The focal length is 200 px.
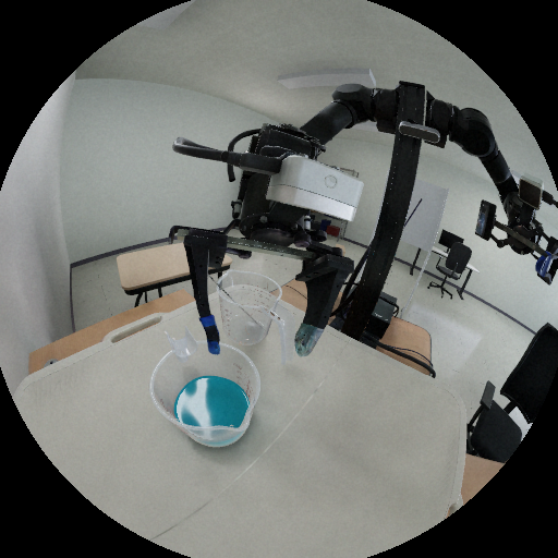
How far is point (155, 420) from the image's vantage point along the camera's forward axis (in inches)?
6.09

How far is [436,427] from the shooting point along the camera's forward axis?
0.552 feet

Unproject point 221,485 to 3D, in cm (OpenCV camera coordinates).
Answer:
(-5.4, 19.4, 11.2)

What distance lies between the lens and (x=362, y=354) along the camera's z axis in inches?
11.98

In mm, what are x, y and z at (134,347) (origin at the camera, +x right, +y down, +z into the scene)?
(-215, 101, 234)

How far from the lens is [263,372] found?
9.94 inches

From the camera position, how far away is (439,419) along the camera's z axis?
18.0cm

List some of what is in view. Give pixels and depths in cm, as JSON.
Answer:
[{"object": "beaker", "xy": [210, 380], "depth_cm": 19.2}]

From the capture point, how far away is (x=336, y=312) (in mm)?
634

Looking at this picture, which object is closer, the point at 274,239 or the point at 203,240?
the point at 203,240

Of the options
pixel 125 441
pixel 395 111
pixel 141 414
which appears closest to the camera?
pixel 125 441

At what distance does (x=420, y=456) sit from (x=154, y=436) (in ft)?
1.030

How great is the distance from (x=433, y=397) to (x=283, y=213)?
35.3cm

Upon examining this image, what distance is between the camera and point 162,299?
685 mm

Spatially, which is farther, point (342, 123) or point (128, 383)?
point (342, 123)

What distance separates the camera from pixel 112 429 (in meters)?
0.121

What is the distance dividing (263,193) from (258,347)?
224mm

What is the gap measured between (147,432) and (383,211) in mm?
543
